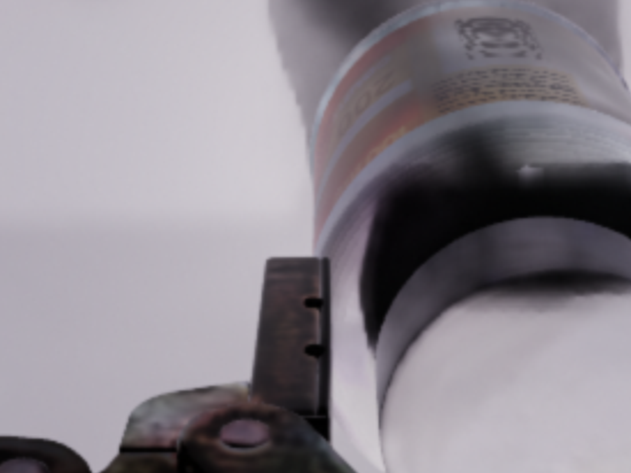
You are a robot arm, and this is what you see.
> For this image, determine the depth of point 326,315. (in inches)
5.9 in
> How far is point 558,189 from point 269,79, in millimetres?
86 mm
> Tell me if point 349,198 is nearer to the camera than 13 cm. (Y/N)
N
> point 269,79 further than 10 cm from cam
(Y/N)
Y
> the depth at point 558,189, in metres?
0.175 m
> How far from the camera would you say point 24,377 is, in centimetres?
27.2 cm
